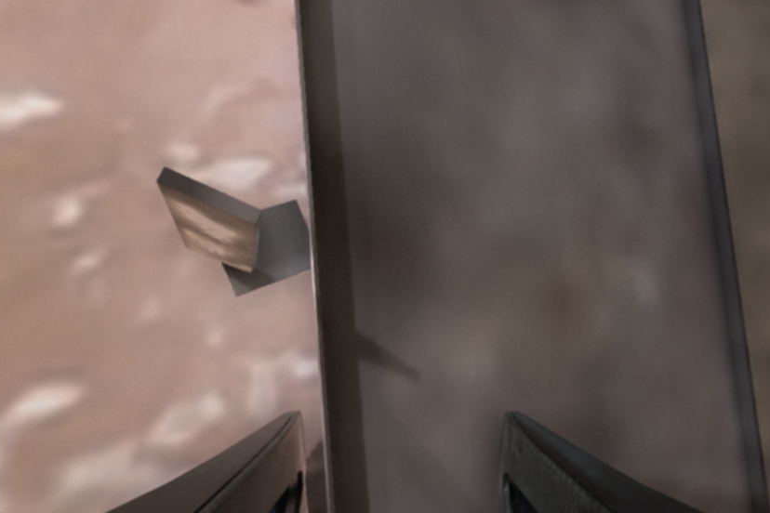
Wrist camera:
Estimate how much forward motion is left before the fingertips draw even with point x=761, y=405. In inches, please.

1.2

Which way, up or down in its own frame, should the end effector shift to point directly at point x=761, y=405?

down

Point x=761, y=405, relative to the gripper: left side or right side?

right

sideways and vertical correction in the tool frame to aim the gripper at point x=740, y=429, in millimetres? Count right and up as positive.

[105, -25]

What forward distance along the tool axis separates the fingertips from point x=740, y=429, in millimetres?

36

